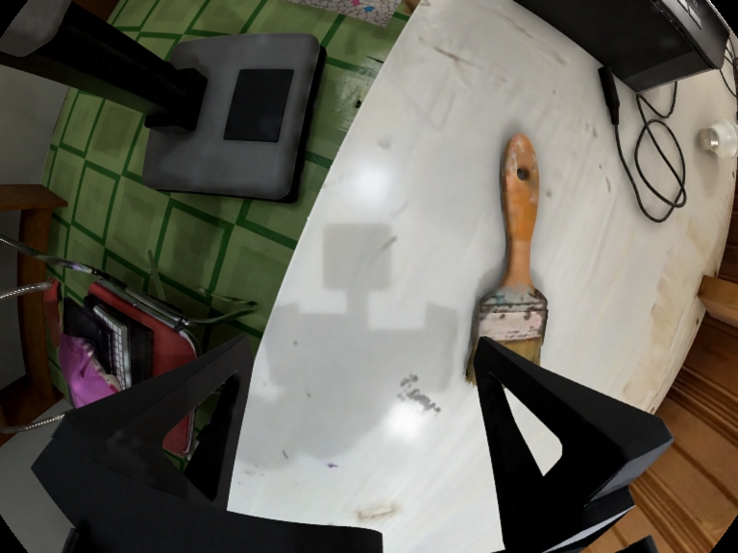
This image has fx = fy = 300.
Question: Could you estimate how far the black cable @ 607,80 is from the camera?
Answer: Approximately 172 millimetres.

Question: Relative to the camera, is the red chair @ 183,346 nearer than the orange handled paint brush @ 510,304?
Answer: Nope.

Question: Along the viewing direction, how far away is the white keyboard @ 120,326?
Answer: Approximately 468 millimetres.

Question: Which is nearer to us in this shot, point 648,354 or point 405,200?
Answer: Point 405,200.

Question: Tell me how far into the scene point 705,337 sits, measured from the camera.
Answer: Approximately 236 millimetres.

